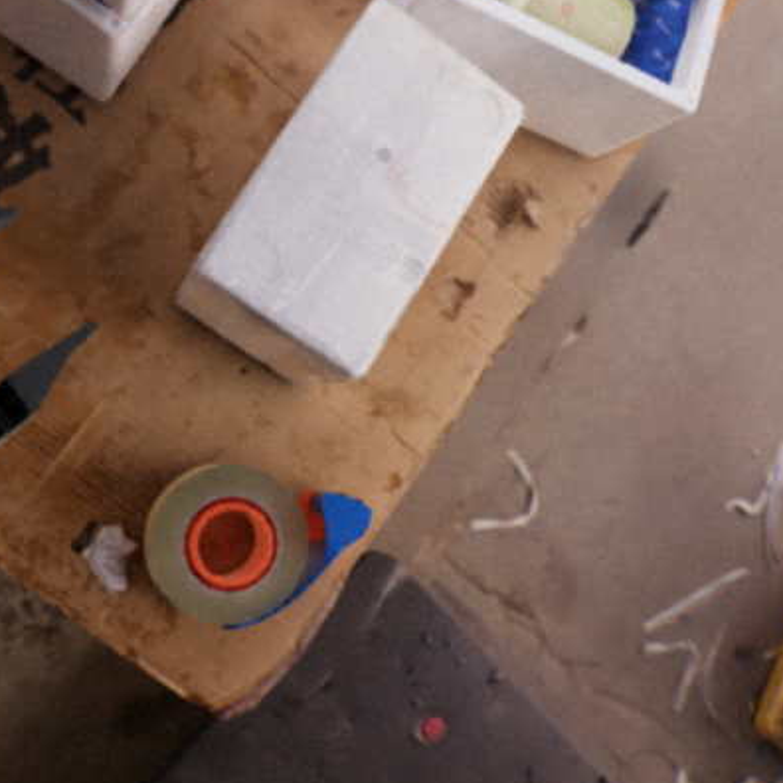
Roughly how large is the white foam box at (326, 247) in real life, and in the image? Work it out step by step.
Actual span ≈ 28.7 cm
Endpoints: (253, 357), (458, 52)
Apparent span = sqrt((458 - 253)^2 + (357 - 52)^2) = 367 px
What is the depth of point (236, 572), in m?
0.832
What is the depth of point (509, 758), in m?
1.494
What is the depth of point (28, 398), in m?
0.436
